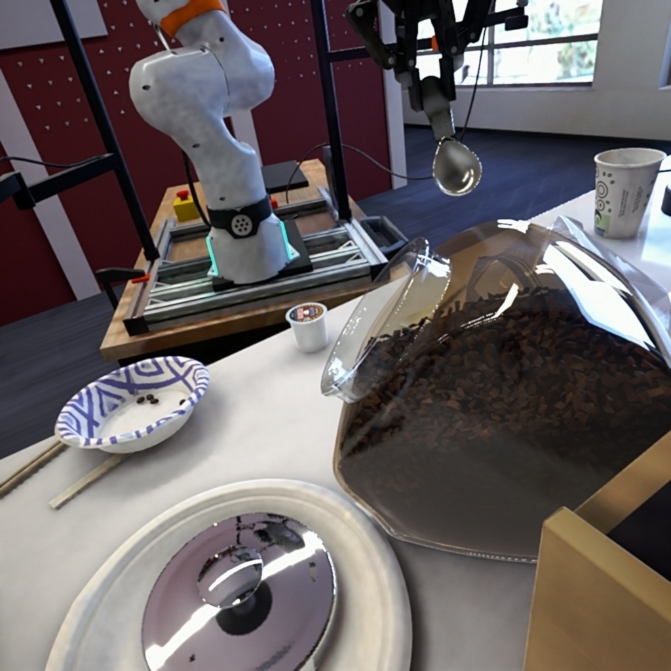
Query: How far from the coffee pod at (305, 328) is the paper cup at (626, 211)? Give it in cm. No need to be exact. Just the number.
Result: 50
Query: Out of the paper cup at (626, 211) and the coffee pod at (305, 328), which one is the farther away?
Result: paper cup
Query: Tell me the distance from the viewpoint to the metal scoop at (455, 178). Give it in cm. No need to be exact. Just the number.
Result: 48
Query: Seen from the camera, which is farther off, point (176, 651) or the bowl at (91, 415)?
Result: bowl at (91, 415)
